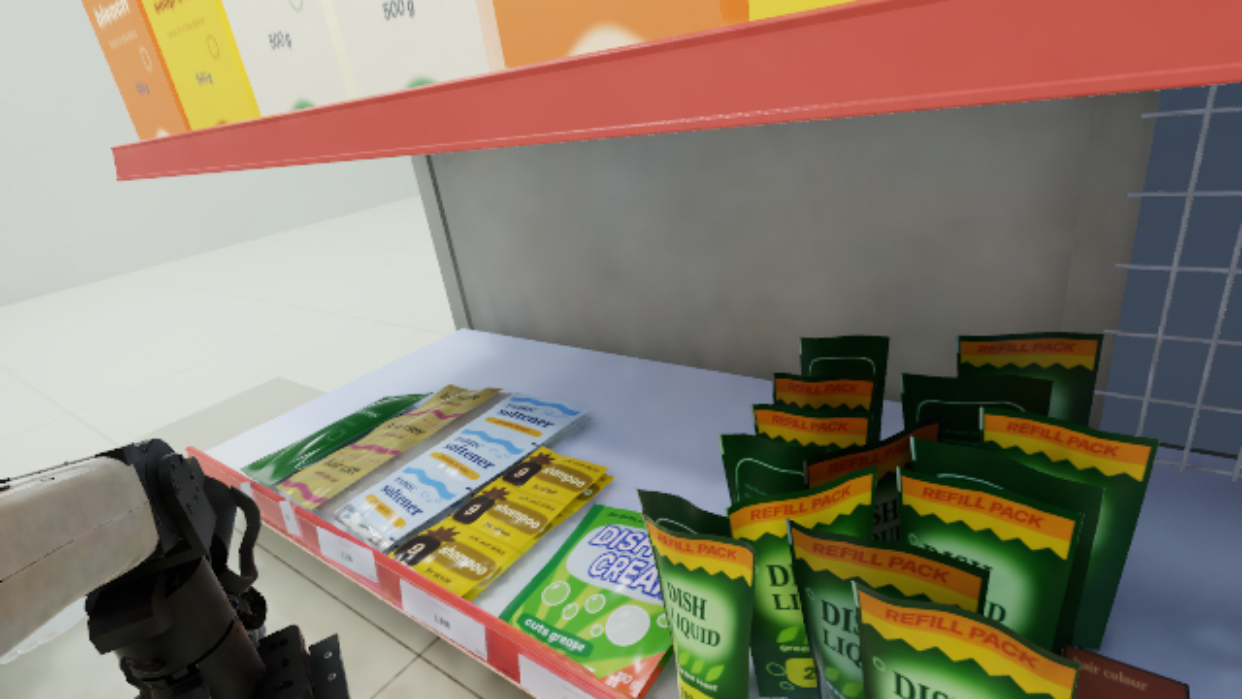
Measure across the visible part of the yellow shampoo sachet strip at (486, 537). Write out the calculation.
Physical size: about 18.8 cm
Opposite edges: (428, 578), (591, 464)
Size in pixels = sqrt((591 - 428)^2 + (578 - 464)^2) = 199 px
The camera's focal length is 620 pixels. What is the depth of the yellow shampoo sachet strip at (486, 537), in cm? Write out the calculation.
Distance = focal length * physical size / size in pixels = 620 * 18.8 / 199 = 58.6 cm
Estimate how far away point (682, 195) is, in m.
0.759
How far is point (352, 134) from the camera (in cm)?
41.5
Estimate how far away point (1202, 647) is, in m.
0.381
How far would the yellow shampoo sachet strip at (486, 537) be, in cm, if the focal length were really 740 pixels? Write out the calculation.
Distance = focal length * physical size / size in pixels = 740 * 18.8 / 199 = 69.9 cm
